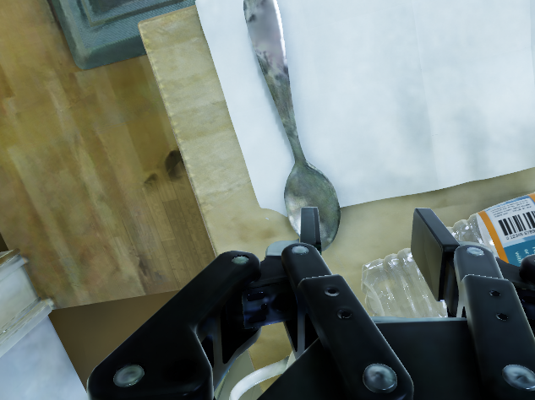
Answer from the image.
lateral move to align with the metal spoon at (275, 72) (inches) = 1.7 to the left
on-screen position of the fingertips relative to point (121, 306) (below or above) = above
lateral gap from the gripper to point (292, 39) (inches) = 1.3 to the left
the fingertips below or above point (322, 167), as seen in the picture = below
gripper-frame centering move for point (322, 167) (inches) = 0.4 to the left, 0.5 down
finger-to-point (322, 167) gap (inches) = 5.3
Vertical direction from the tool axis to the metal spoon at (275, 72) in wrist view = up
